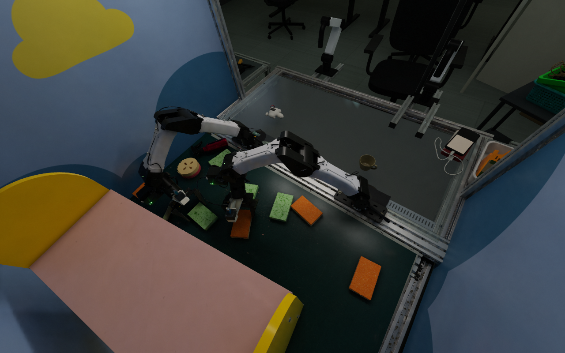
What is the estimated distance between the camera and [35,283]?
51.4cm

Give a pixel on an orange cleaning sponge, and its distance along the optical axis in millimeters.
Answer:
[309,209], 830 millimeters

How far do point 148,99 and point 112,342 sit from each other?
0.88 meters

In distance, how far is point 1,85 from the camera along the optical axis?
1.881 feet

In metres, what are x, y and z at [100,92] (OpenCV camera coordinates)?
(-0.658, -0.304, 0.753)

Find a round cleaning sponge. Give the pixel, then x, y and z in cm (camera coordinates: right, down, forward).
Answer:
(192, 164), at (-43.3, -5.6, 99.7)

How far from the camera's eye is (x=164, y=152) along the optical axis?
29.58 inches

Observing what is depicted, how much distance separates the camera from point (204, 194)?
94.4cm

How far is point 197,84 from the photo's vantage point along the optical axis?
41.09 inches

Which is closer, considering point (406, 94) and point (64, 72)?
point (64, 72)

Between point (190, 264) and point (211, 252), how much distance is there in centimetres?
4.2

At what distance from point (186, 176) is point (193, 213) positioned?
20.8 cm

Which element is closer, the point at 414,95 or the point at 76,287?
the point at 76,287

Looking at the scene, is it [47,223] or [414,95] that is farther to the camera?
[414,95]

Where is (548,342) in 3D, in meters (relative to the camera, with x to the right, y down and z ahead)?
(0.364, 0.227, 0.285)

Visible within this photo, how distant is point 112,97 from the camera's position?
0.79 metres

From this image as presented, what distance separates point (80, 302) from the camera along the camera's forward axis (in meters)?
0.37

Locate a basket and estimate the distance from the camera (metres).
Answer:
[557, 107], 1.149 metres

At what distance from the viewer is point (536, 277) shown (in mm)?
355

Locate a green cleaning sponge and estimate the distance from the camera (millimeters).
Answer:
[202,212], 871 millimeters

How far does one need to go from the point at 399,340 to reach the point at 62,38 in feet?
4.48
